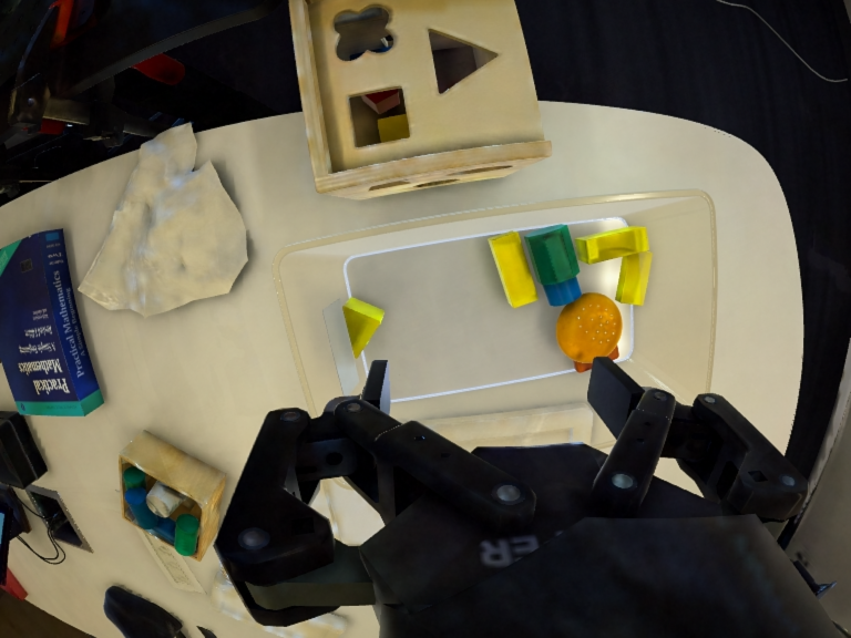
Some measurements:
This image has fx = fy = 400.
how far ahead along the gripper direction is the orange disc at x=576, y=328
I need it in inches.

6.6 in

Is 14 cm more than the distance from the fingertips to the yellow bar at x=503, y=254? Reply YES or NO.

NO

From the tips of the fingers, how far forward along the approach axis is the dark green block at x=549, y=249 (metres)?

0.167 m

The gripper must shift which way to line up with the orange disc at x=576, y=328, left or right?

right

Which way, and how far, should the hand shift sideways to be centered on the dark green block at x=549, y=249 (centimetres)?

right by 8.0 cm

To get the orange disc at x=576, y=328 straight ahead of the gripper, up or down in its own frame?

down

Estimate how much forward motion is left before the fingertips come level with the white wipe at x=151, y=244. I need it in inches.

7.3 in

